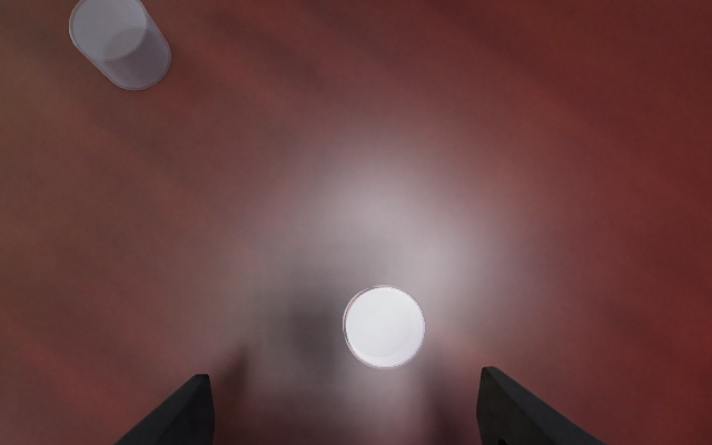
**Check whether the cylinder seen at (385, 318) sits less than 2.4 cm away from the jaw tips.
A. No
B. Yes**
A

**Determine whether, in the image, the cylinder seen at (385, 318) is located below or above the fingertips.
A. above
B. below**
A

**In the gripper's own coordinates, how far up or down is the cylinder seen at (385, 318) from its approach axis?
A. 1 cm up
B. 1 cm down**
B

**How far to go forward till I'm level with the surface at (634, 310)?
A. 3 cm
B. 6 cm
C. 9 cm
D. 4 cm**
B

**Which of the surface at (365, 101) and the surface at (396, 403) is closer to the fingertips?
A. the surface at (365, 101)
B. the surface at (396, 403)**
B

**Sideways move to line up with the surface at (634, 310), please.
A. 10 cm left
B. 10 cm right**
B

